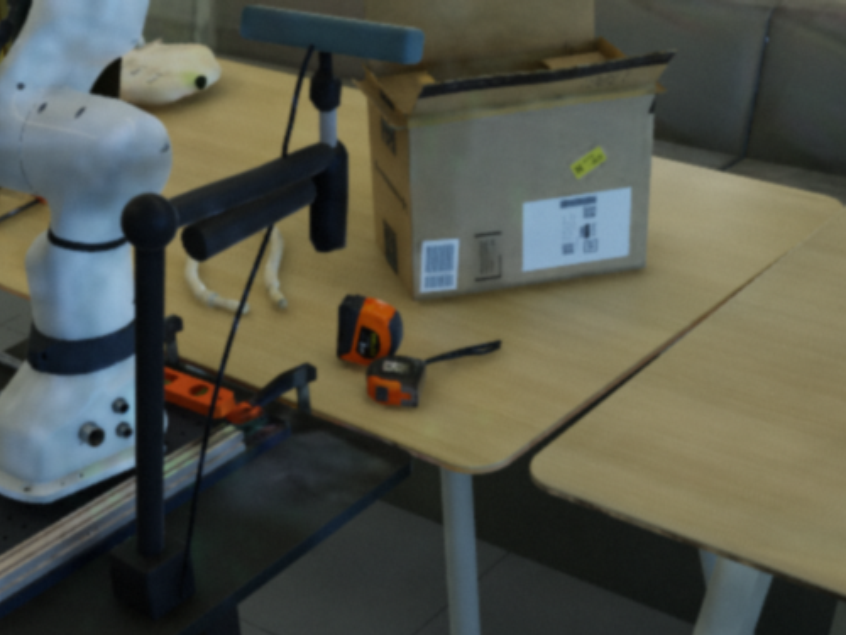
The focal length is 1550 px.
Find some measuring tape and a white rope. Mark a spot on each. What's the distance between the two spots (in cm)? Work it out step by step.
Measuring tape: pixel (364, 324), depth ≈ 191.4 cm
White rope: pixel (271, 276), depth ≈ 215.6 cm
Offset in the image plane ≈ 14.5 cm
Depth offset = 215.6 - 191.4 = 24.2 cm
Straight-line distance = √(offset in the image plane² + depth offset²) = √(14.5² + 24.2²) = 28.2 cm
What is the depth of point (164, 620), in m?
1.488
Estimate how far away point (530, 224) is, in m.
2.059
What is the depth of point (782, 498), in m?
1.636
